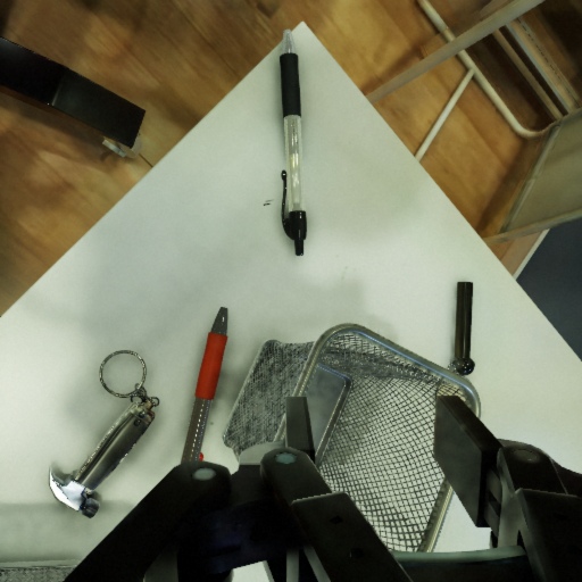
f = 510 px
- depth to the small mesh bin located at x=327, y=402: 34.0 centimetres
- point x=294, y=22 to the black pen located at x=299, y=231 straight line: 98.4 centimetres
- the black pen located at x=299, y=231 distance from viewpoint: 32.3 centimetres
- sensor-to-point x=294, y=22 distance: 113.2 centimetres
